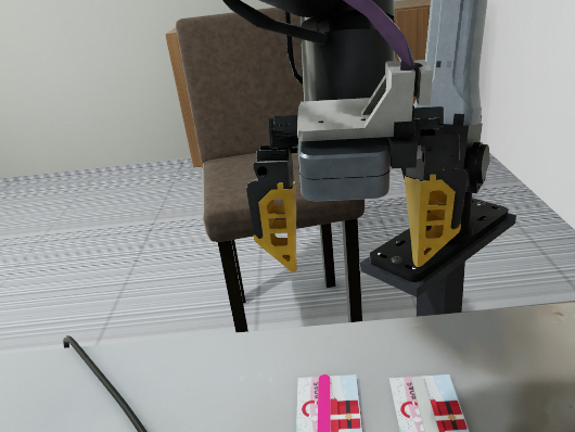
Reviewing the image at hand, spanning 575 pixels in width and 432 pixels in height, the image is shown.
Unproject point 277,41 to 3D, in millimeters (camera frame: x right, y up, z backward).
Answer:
(-31, 534, -1551)

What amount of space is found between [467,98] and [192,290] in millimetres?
1629

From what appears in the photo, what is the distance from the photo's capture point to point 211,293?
1.936 metres

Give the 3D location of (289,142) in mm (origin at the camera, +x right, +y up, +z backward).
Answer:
(1, 45, -312)

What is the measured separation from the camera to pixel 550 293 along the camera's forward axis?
170.6 cm

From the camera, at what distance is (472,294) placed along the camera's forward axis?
174.9 cm

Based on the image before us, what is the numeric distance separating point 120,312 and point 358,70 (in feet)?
5.900

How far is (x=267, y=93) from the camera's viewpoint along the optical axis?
62.28 inches

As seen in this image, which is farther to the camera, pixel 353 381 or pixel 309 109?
pixel 353 381

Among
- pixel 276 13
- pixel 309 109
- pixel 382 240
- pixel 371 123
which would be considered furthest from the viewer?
pixel 382 240

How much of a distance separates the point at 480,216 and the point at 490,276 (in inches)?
52.56

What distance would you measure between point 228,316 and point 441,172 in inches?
62.49

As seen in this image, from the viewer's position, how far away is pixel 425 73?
0.211 m

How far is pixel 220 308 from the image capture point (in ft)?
6.040

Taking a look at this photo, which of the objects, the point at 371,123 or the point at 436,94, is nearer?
the point at 371,123

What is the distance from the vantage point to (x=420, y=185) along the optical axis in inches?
11.47

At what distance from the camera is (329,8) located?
0.267 metres
